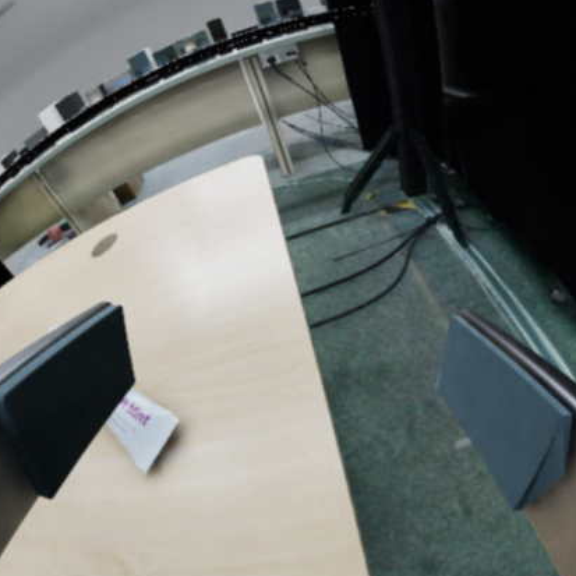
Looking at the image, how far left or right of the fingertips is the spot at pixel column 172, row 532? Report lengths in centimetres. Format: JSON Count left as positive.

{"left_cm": 7.3}

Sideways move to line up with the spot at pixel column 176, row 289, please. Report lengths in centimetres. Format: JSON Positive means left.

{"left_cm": 10.9}

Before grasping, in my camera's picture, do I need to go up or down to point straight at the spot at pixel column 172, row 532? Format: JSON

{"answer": "down"}

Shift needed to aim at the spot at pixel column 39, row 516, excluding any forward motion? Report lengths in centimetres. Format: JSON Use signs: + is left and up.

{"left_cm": 21.4, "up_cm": -19.0}

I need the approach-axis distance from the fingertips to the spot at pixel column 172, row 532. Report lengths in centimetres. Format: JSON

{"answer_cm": 4.6}

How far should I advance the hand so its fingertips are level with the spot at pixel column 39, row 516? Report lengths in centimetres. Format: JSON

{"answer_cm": 5.6}

